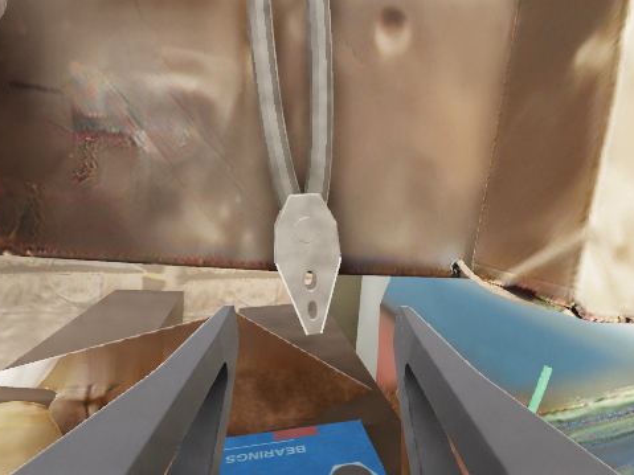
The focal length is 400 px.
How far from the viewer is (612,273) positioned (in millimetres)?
121

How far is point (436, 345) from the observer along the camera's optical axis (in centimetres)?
8.3

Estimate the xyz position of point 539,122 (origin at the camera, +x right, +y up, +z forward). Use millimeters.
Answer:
(82, 42, 145)

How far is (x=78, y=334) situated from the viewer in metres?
0.62

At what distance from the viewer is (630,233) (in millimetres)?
121

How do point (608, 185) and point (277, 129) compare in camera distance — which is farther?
point (277, 129)

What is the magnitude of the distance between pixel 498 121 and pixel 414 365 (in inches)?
5.00

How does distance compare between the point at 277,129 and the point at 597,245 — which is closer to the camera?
the point at 597,245

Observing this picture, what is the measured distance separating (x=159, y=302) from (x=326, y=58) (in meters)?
0.78

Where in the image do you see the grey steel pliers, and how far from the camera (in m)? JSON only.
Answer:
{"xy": [305, 238], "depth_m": 0.153}

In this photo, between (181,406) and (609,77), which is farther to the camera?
(609,77)

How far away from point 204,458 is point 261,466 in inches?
13.66

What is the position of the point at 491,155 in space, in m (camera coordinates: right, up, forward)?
(0.076, 0.036, 0.172)

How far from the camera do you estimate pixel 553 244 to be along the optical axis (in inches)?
5.15

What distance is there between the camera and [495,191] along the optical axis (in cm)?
16.6

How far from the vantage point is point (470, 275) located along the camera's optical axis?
16.9 centimetres

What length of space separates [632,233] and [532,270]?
0.099ft

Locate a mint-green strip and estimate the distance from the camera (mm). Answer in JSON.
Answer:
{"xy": [540, 383], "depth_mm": 157}

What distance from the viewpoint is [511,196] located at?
0.510ft
